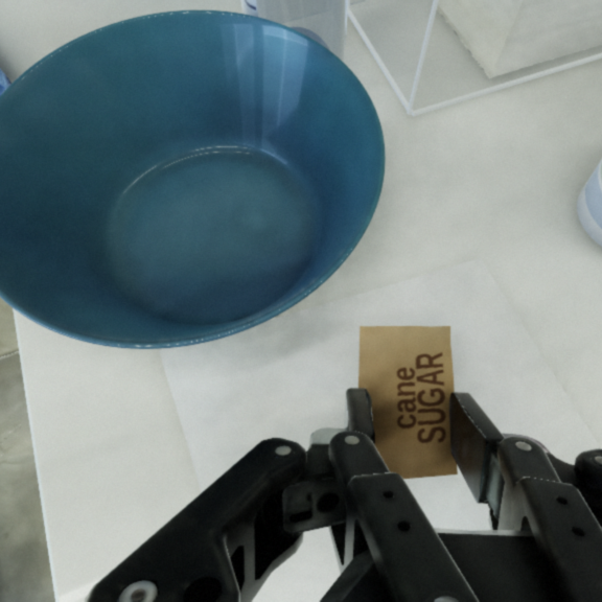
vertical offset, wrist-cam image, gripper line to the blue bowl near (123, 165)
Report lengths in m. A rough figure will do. up: 0.10
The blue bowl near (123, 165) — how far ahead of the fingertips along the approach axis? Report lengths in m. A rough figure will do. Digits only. 0.10
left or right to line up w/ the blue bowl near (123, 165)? left
